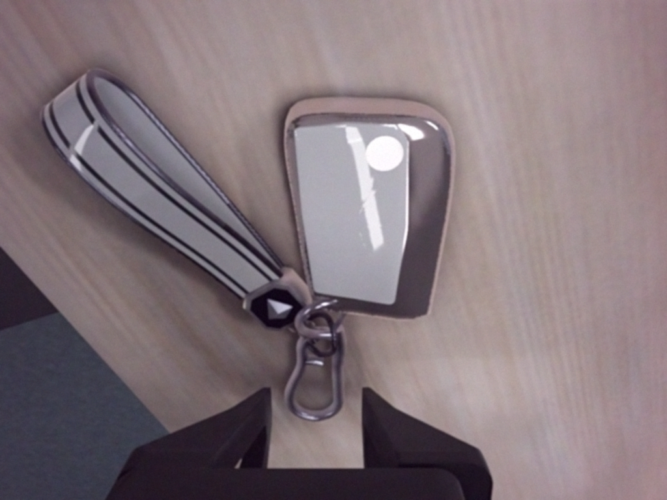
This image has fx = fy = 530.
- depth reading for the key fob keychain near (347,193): 13.2 centimeters
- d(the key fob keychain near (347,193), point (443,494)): 7.0 centimeters
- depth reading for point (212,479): 10.7 centimeters
